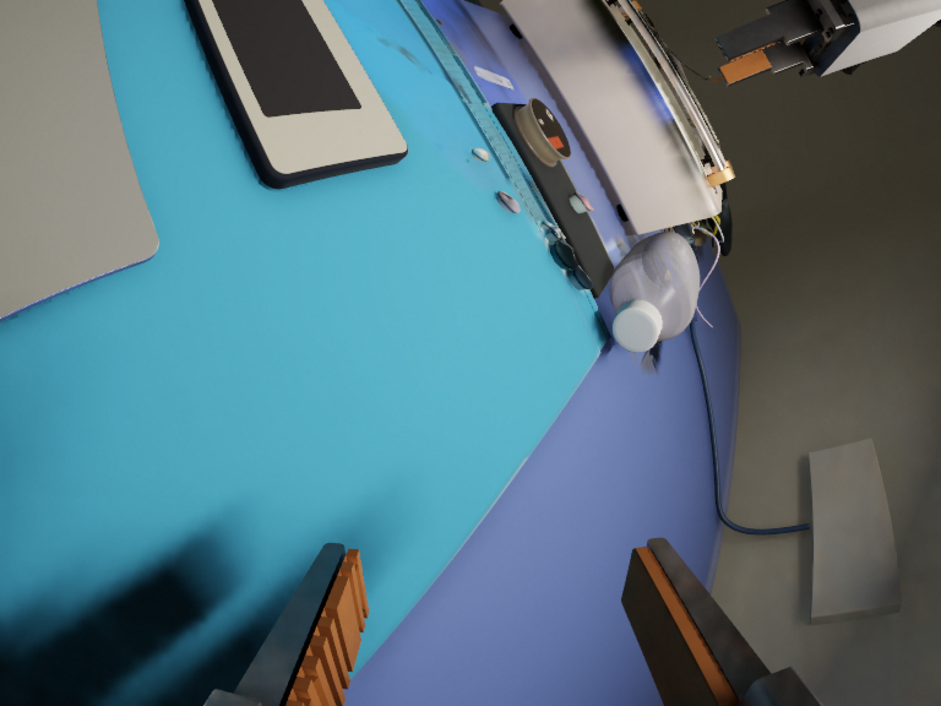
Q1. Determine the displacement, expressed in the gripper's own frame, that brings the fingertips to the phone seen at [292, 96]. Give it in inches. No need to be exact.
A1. You'd move 3 in left, 5 in up and 3 in forward.

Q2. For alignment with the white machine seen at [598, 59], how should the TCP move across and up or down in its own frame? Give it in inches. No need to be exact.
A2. It's 4 in right and 10 in up.

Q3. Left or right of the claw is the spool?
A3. Easy: right.

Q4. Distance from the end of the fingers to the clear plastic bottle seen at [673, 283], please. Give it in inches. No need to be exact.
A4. Looks like 10 in.

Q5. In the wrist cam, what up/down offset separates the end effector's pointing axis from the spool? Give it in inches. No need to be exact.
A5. Move 6 in up.

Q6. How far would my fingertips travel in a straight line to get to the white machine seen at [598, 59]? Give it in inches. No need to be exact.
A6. Distance is 16 in.

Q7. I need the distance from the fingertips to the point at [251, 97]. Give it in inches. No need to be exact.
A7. My estimate: 6 in.

